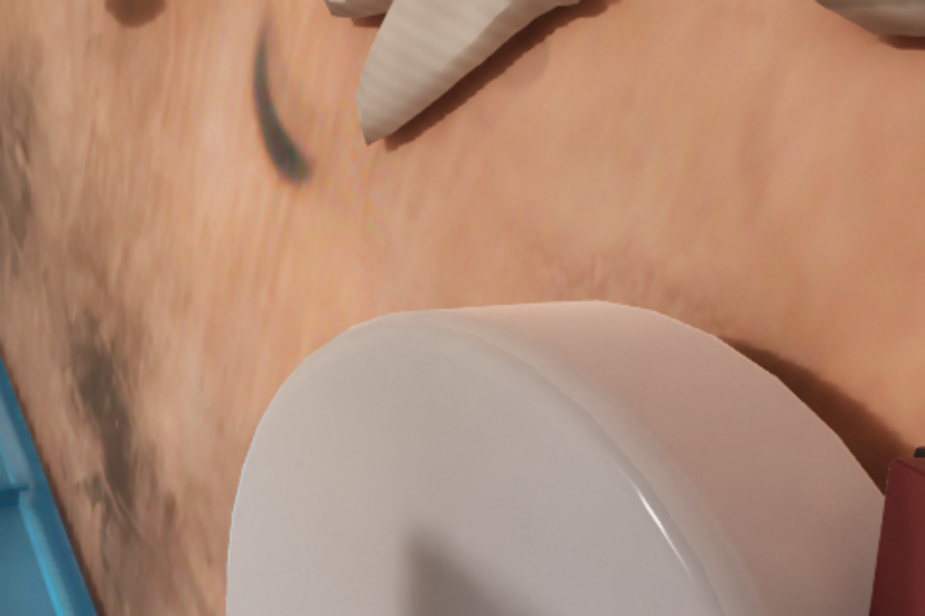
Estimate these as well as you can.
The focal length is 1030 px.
In which direction and by how much should the end effector translate sideways to align with the point at (869, 491)? Use centimeters. Roughly is fine.
5 centimeters to the right
Still short of the point at (497, 373) after the jaws advance 0.89 centimeters straight ahead?
yes
Camera view: the point at (497, 373) left or right of the gripper?
right
